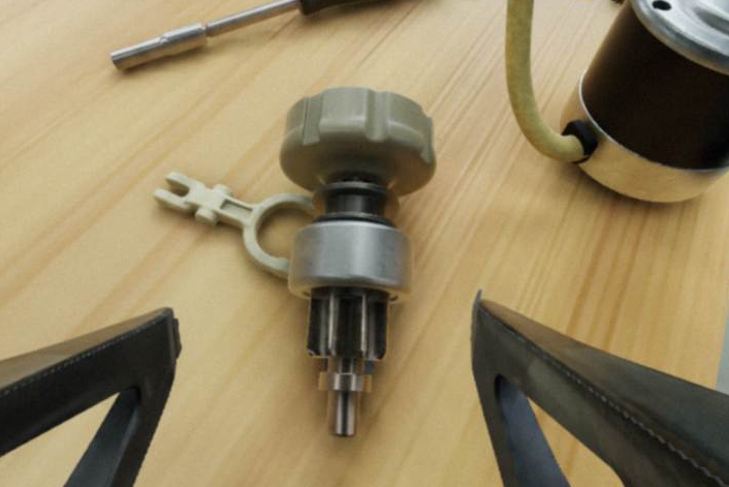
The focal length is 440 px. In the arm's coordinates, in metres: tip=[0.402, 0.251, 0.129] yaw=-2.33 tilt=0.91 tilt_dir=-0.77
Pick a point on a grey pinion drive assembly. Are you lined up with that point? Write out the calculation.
Grey pinion drive assembly: pixel (369, 251)
Going straight down, the gripper lands at: (333, 364)
Offset right in the image ≈ 0.012 m
Offset up in the image ≈ 0.028 m
Image right, in the arm's axes = (cos(yaw), sin(yaw)) = (cos(-2.33), sin(-2.33)) = (-0.688, -0.725)
Image up, in the arm's axes = (-sin(yaw), cos(yaw)) = (0.725, -0.688)
Move = offset right × image right + offset up × image up = 0.012 × (-0.688, -0.725) + 0.028 × (0.725, -0.688) = (0.012, -0.028) m
New position = tip + move = (0.402, 0.251) + (0.012, -0.028) = (0.414, 0.223) m
Distance to move = √(0.012² + (-0.028)²) = 0.030 m
Lined up (within 0.02 m)? 0.030 ≥ 0.02, so no
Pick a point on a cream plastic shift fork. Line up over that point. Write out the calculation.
Cream plastic shift fork: pixel (201, 199)
Going straight down, the gripper lands at: (333, 364)
Offset right in the image ≈ -0.058 m
Offset up in the image ≈ 0.069 m
Image right, in the arm's axes = (cos(yaw), sin(yaw)) = (cos(-2.33), sin(-2.33)) = (-0.688, -0.725)
Image up, in the arm's axes = (-sin(yaw), cos(yaw)) = (0.725, -0.688)
Move = offset right × image right + offset up × image up = -0.058 × (-0.688, -0.725) + 0.069 × (0.725, -0.688) = (0.090, -0.005) m
New position = tip + move = (0.402, 0.251) + (0.090, -0.005) = (0.492, 0.246) m
Distance to move = √(0.090² + (-0.005)²) = 0.090 m
Lined up already (within 0.02 m)? 0.090 ≥ 0.02, so no
